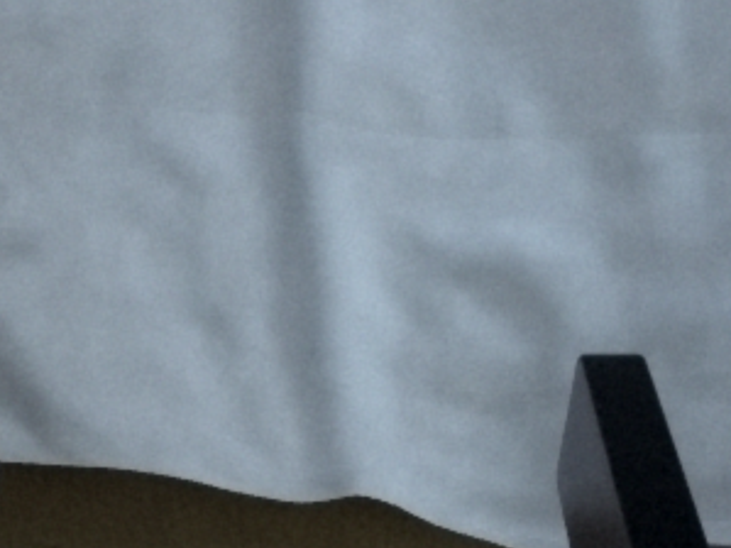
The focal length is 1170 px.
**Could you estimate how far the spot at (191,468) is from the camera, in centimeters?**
approx. 25.3 centimeters

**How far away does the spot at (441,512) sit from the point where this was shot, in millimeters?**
approx. 224 millimeters

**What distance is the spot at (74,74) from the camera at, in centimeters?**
approx. 21.0 centimeters

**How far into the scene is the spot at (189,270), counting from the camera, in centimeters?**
approx. 22.1 centimeters

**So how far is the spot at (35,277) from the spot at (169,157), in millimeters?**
approx. 48 millimeters

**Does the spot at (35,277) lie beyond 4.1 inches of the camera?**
yes

